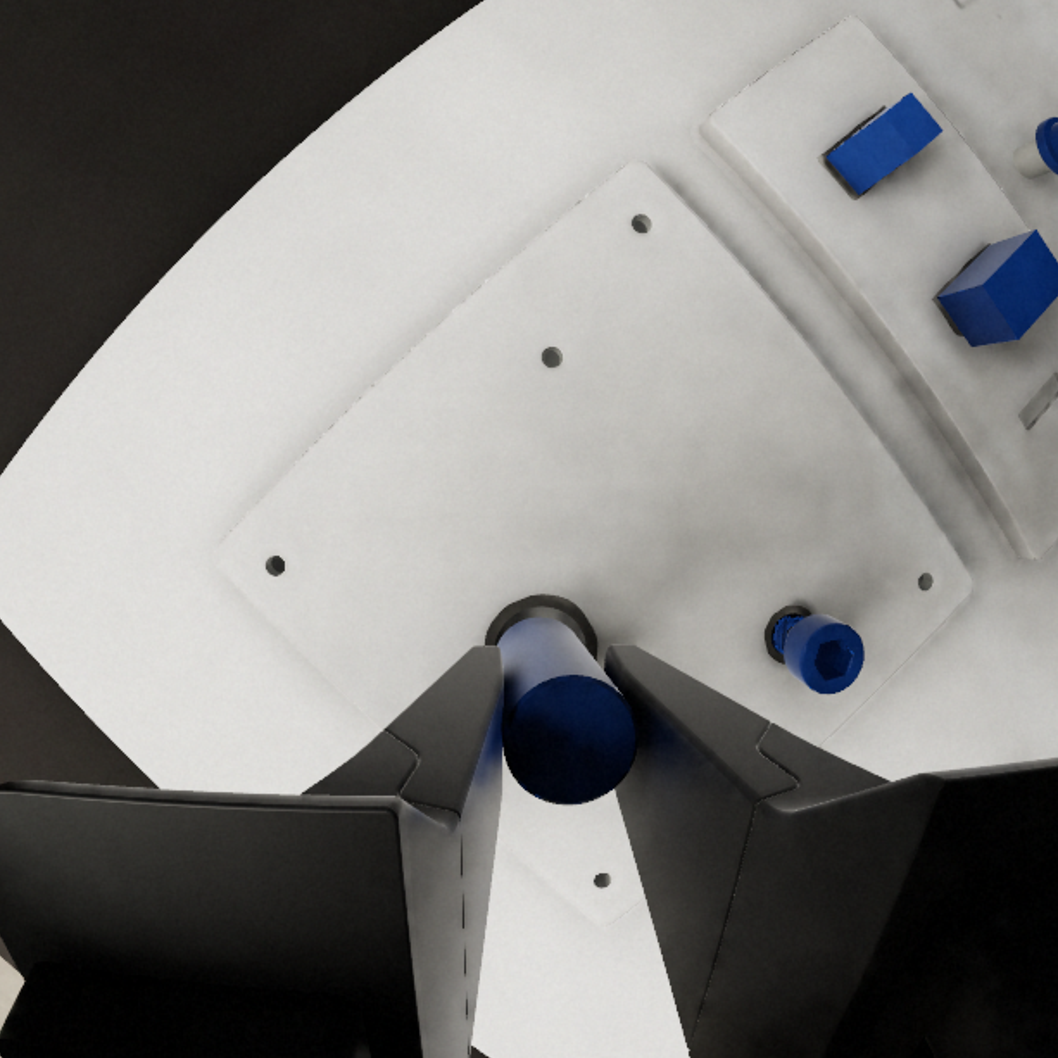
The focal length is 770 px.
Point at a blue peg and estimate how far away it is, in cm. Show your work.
Position in the image: (592, 727)
Edges: (502, 713), (631, 708)
Size in the image = sqrt((631 - 502)^2 + (713 - 708)^2) = 129 px
Physical size ≈ 1.5 cm
Distance = focal length * physical size / size in the image = 770 * 1.5 / 129 = 9.0 cm
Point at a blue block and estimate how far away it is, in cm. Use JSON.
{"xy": [906, 116], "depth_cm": 10.5}
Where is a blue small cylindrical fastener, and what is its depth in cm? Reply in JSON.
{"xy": [832, 656], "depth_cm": 12.9}
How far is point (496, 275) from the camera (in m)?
0.126
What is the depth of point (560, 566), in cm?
13.8
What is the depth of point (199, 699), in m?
0.149
